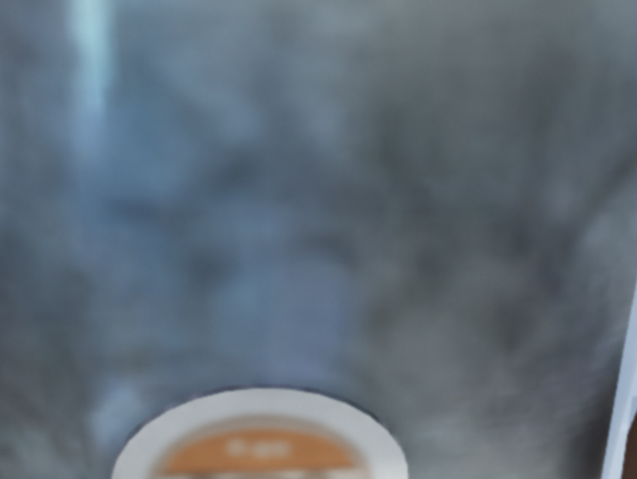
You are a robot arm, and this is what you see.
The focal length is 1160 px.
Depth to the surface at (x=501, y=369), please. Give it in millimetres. About 127mm
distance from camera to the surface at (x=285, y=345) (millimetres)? About 120mm
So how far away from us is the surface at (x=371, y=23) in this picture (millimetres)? About 98mm
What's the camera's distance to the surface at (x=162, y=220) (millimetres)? About 108mm
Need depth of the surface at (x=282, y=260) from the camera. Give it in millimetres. About 112mm
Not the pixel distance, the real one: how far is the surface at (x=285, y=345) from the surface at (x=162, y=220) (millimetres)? About 21mm
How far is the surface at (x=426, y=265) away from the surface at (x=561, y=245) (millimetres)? About 14mm
